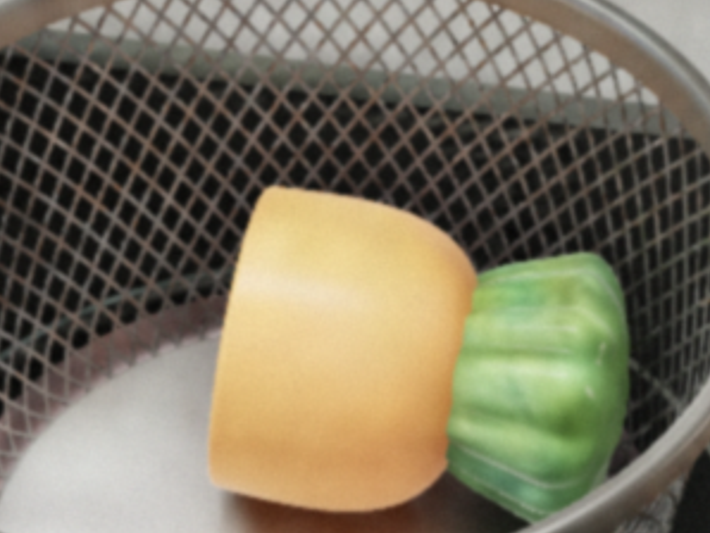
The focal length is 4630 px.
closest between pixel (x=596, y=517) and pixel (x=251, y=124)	pixel (x=596, y=517)
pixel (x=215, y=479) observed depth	21.1 inches
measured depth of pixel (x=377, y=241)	20.8 inches
